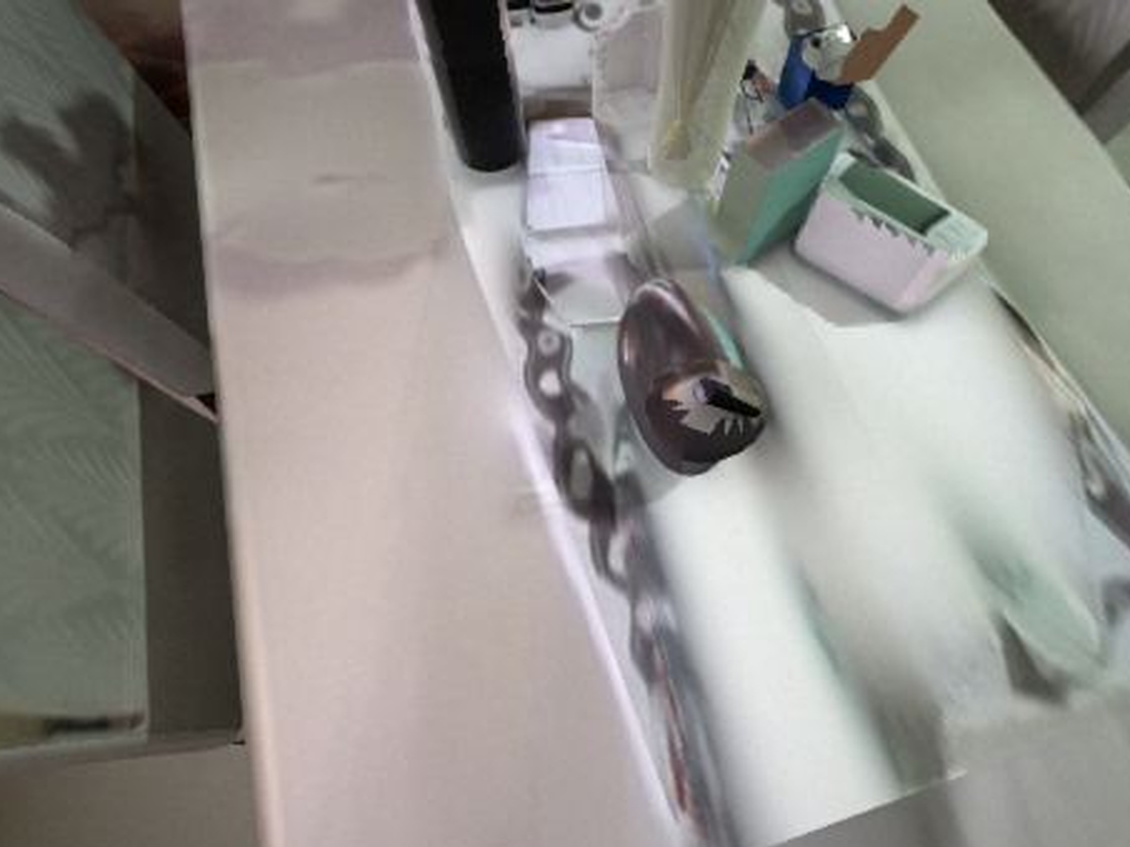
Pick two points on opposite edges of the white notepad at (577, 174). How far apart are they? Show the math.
Physical span ≈ 7.8 cm
Edge pixels: (527, 178), (606, 173)
Apparent span = √((606 − 527)² + (178 − 173)²) = 79 px
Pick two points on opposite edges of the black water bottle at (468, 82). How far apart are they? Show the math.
Physical span ≈ 7.3 cm
Edge pixels: (437, 90), (517, 72)
Apparent span = √((517 − 437)² + (90 − 72)²) = 82 px
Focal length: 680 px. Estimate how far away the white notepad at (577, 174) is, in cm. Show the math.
Depth = focal length × physical span ÷ apparent span = 680 × 7.8 ÷ 79 = 67.1 cm
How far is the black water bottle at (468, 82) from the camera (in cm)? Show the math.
Depth = focal length × physical span ÷ apparent span = 680 × 7.3 ÷ 82 = 60.5 cm
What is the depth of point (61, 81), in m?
0.788
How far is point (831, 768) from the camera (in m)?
0.470
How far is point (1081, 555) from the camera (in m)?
0.523
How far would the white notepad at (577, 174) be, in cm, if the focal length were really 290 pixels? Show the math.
Depth = focal length × physical span ÷ apparent span = 290 × 7.8 ÷ 79 = 28.6 cm
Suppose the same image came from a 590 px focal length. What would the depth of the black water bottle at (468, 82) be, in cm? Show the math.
Depth = focal length × physical span ÷ apparent span = 590 × 7.3 ÷ 82 = 52.5 cm
